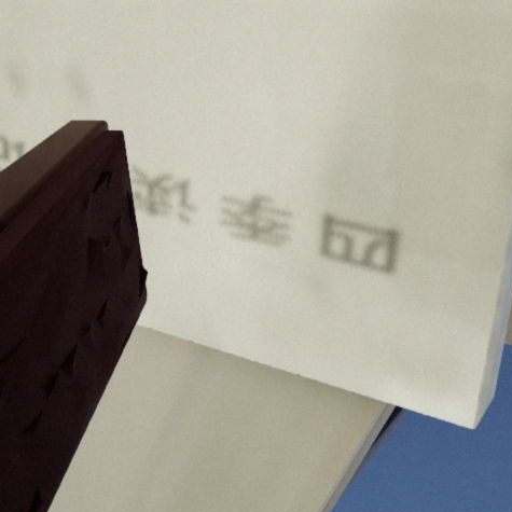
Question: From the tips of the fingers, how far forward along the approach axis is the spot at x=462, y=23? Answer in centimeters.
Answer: about 6.5 centimeters

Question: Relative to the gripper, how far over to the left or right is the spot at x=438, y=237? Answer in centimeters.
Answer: 1.8 centimeters right

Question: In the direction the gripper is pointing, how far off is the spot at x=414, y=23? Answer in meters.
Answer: about 0.070 meters

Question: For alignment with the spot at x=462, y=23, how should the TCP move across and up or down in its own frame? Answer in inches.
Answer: 0.8 inches right, then 0.4 inches up

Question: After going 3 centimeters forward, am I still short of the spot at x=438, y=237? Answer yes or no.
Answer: yes

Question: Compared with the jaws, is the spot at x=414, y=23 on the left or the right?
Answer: right

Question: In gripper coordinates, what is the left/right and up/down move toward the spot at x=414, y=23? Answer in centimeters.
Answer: 1.3 centimeters right, then 1.0 centimeters up

